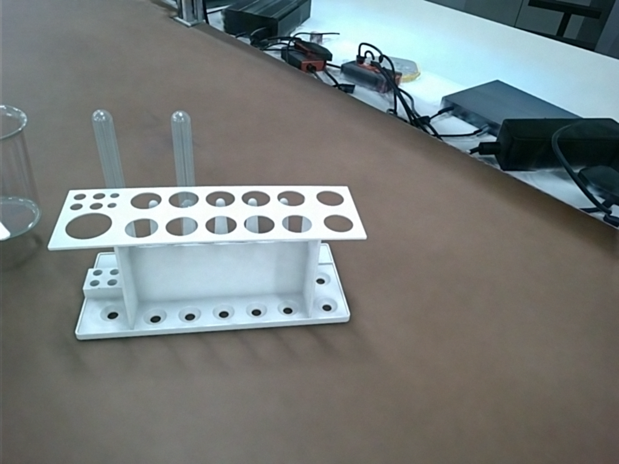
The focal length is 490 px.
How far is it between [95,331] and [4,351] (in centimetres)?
6.6

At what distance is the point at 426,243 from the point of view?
1.727ft

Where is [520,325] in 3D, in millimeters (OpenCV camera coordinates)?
(190, 85, 442)

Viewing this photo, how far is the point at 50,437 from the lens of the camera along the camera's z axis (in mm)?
324

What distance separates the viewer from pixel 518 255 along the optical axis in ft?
1.717

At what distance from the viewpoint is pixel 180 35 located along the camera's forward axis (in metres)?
1.019

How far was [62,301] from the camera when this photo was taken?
418mm

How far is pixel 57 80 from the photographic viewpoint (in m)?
0.783

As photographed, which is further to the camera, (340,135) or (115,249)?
(340,135)

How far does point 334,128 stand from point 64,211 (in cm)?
44.9

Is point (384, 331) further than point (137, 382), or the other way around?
point (384, 331)

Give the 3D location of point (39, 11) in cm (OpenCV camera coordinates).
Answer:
(-58.9, -48.1, 106.6)

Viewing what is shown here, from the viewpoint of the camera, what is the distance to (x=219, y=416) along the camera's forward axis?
347mm

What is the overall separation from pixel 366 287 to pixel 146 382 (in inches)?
8.27

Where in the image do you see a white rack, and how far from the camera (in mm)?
[275,288], 435 mm

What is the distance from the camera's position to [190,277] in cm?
41.1

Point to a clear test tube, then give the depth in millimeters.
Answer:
[105, 124], 366 millimeters

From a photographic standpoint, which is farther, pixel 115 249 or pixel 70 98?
pixel 70 98

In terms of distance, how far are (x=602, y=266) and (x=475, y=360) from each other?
22.0 cm
